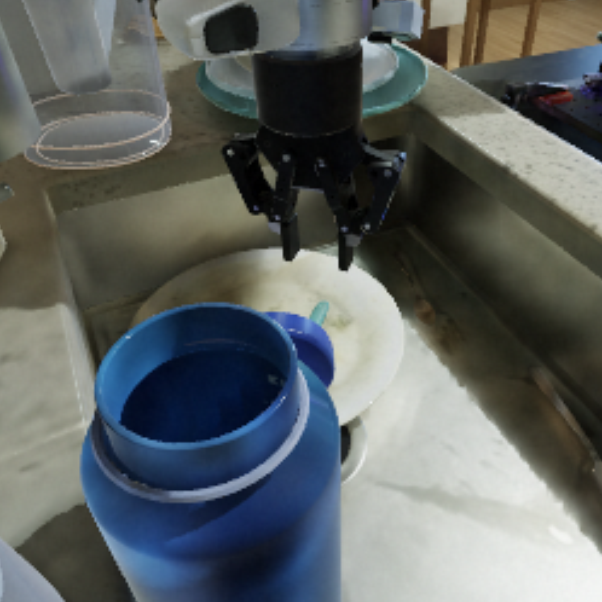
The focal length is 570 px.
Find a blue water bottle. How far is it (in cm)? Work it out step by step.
Position in the image: (238, 595)
Edge pixels: (99, 528), (340, 528)
Size in pixels = 340 - 99 = 241 px
True size ~ 9.2 cm
Depth = focal length * true size / size in pixels = 570 * 9.2 / 241 = 21.8 cm
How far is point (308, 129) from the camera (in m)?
0.377
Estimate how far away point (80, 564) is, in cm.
26.1
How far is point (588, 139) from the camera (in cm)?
73.5
